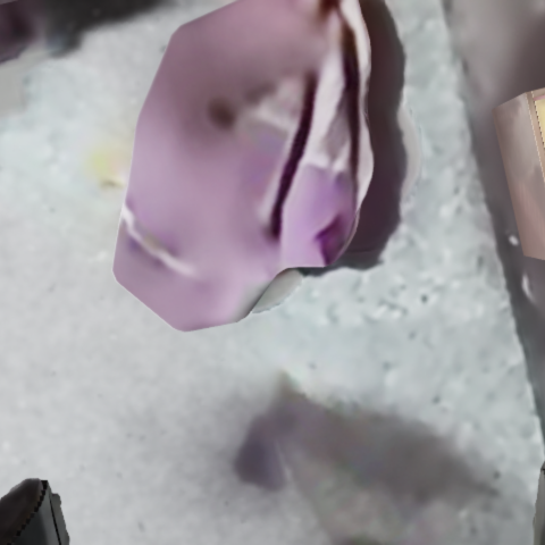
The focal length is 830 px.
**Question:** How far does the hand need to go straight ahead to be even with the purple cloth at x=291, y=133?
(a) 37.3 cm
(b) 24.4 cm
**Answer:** a

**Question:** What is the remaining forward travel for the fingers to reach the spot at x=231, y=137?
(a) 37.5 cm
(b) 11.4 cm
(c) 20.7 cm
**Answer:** a

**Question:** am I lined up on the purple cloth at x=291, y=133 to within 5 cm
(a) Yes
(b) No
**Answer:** b

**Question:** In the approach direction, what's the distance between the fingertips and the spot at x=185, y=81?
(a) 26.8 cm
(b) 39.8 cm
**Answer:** b

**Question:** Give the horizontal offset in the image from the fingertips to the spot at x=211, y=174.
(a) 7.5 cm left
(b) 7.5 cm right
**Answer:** a

